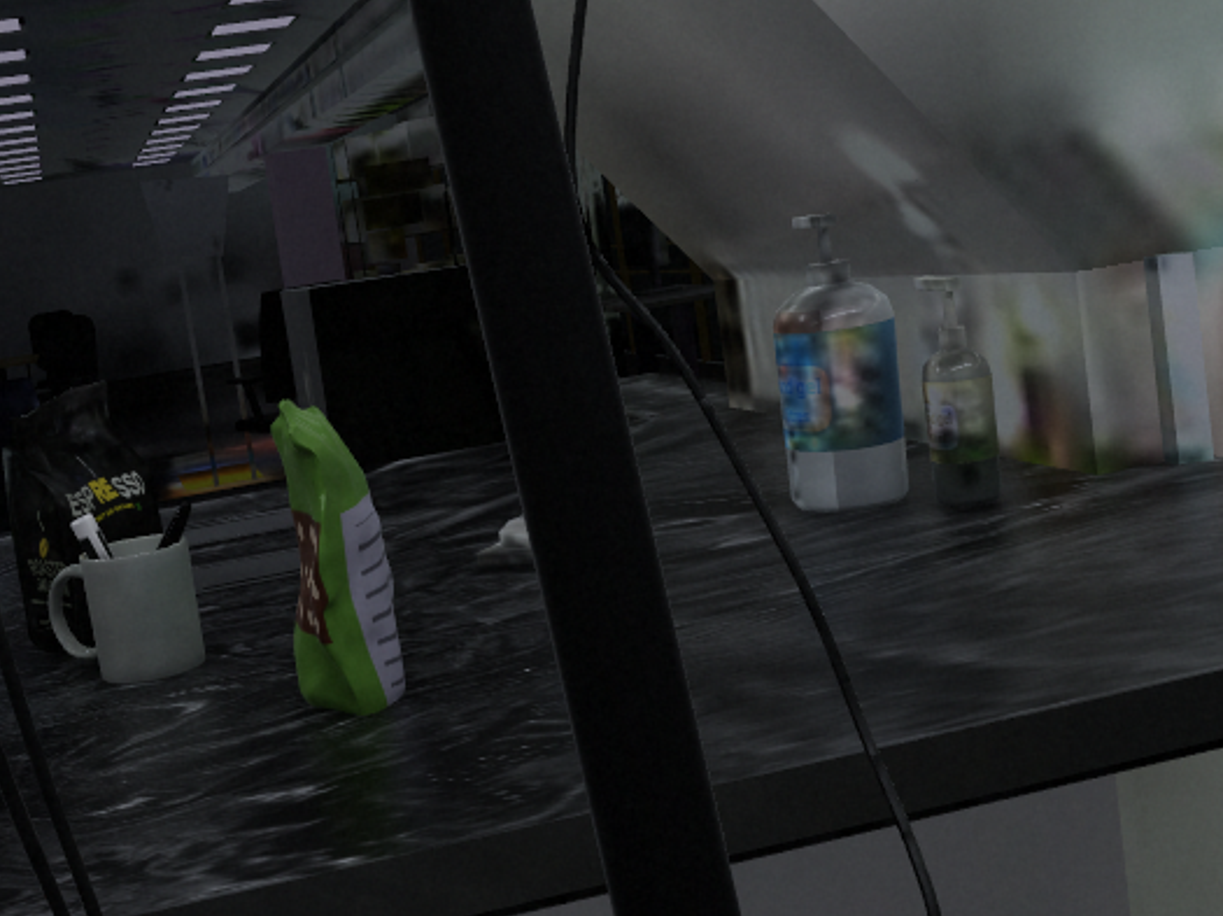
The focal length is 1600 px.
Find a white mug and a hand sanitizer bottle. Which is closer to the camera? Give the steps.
White mug: at (136, 630), depth ≈ 118.3 cm
Hand sanitizer bottle: at (823, 360), depth ≈ 137.0 cm
Depths: 118.3 < 137.0
Closer to the camera: white mug
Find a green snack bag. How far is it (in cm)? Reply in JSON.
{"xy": [322, 506], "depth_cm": 99.5}
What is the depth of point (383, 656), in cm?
103.8
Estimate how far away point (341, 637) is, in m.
1.01
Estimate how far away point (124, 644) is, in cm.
118.6
